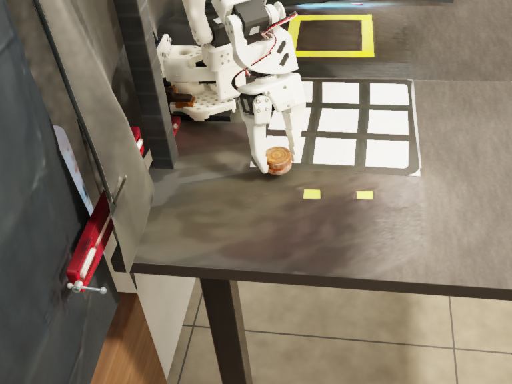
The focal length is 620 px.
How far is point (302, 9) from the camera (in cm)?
103.3
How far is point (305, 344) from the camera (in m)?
1.41
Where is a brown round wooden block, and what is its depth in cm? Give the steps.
Location: (282, 161)
Edge pixels: (276, 146), (281, 174)
Span in the image = sqrt((281 - 276)^2 + (174 - 146)^2) = 28 px
Physical span ≈ 3.4 cm
Depth = focal length * physical span / span in the image = 620 * 3.4 / 28 = 75.3 cm
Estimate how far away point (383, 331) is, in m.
1.42
